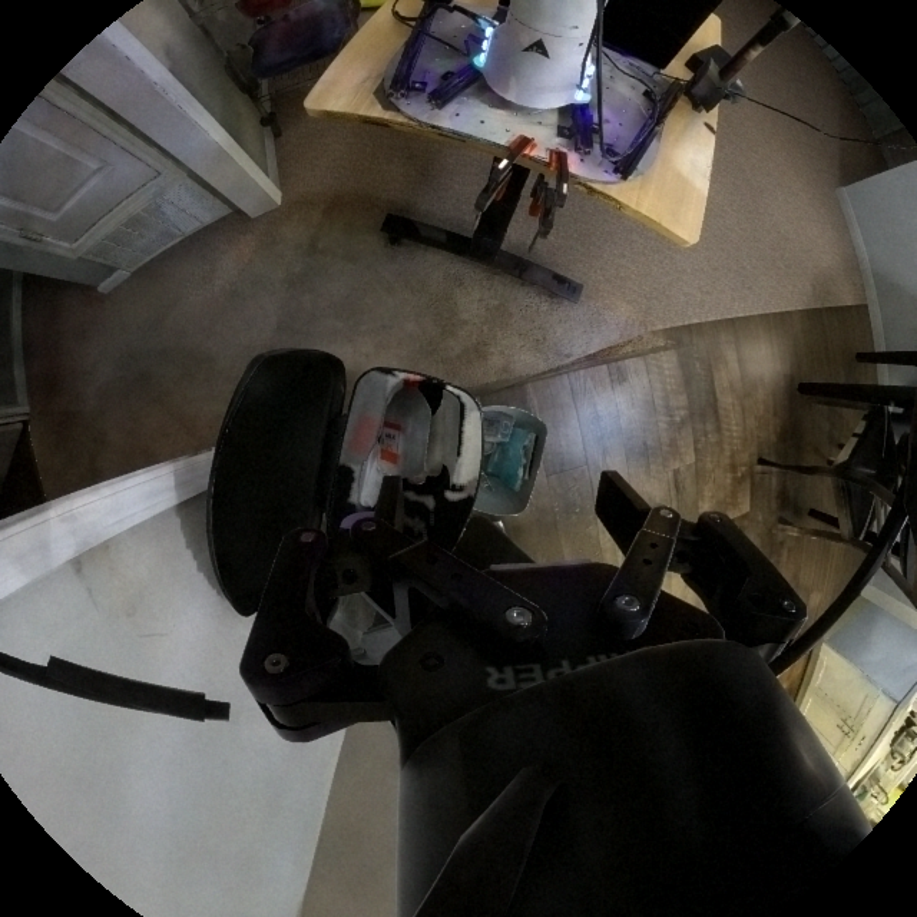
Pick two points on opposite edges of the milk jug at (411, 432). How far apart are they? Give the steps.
Actual size ≈ 11.8 cm
Edge pixels: (382, 428), (428, 435)
Size in the image = √((428 - 382)² + (435 - 428)²) = 47 px
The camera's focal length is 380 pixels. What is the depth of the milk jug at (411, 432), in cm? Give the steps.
Distance = focal length × actual size / size in the image = 380 × 11.8 / 47 = 95.4 cm
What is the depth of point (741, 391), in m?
1.264
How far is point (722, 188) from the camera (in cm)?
109.3
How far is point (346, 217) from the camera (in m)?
1.109
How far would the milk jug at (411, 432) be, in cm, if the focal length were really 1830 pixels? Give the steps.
Distance = focal length × actual size / size in the image = 1830 × 11.8 / 47 = 459.4 cm
